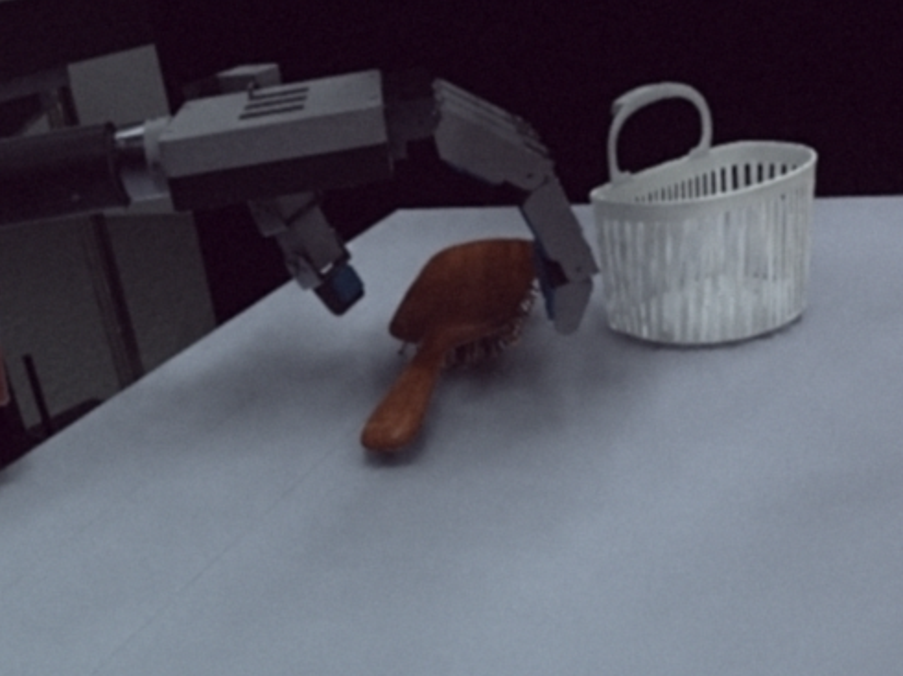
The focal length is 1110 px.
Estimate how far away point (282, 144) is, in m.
0.545
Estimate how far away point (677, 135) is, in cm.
175.6
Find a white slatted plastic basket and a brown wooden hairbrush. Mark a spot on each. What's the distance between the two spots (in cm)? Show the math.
White slatted plastic basket: pixel (671, 317), depth ≈ 64.7 cm
Brown wooden hairbrush: pixel (433, 308), depth ≈ 67.5 cm
Offset in the image plane ≈ 13.7 cm
Depth offset = 67.5 − 64.7 = 2.8 cm
Total distance = √(offset in the image plane² + depth offset²) = √(13.7² + 2.8²) = 14.0 cm
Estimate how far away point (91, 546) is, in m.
0.555
